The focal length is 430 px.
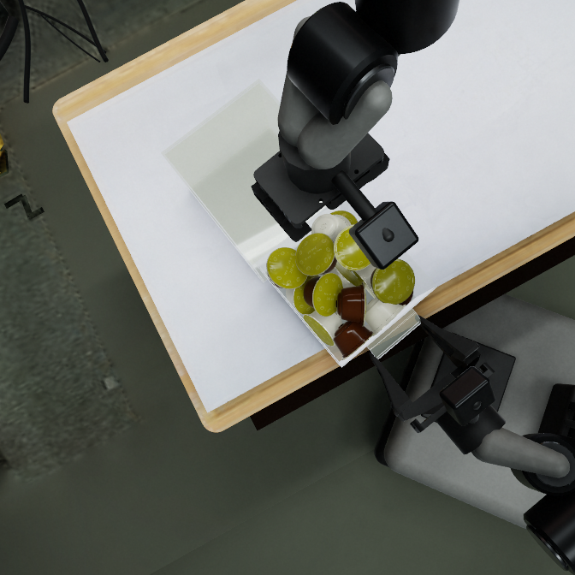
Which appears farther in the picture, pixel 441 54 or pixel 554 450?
pixel 441 54

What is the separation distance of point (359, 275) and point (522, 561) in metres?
0.993

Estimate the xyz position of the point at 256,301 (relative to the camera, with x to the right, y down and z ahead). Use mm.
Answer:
(-44, 20, 614)

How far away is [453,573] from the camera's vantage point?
3.490 feet

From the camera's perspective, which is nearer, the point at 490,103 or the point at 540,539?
the point at 540,539

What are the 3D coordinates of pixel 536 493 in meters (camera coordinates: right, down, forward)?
(0.525, 0.435, 0.899)

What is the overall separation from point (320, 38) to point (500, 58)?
0.523 m

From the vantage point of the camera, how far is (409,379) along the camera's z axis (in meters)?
1.046

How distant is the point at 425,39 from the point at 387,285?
0.960 feet

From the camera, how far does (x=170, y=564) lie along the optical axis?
1.123 metres

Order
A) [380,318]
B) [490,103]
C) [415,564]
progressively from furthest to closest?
[415,564] → [490,103] → [380,318]

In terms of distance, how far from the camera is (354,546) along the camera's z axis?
1.094 m

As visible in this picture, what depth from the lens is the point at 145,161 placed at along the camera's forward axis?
0.666m

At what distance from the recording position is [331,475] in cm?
112.8

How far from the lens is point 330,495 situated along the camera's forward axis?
1.120m

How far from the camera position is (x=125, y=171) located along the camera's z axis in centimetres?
66.6

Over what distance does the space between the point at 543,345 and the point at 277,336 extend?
2.235 feet
